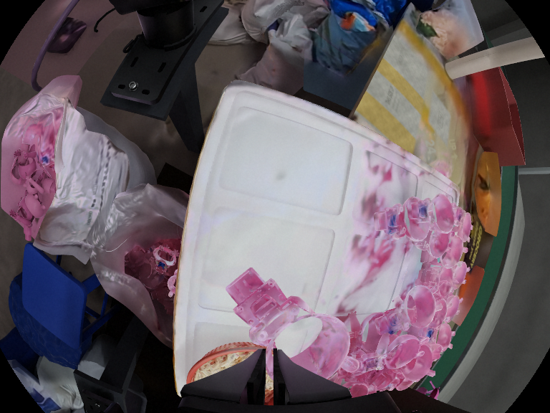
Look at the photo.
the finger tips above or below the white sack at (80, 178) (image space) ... below
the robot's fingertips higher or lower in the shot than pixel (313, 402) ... higher
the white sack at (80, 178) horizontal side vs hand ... left
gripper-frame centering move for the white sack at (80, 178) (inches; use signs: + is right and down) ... (-13.8, -6.2)
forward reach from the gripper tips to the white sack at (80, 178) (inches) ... 5.7
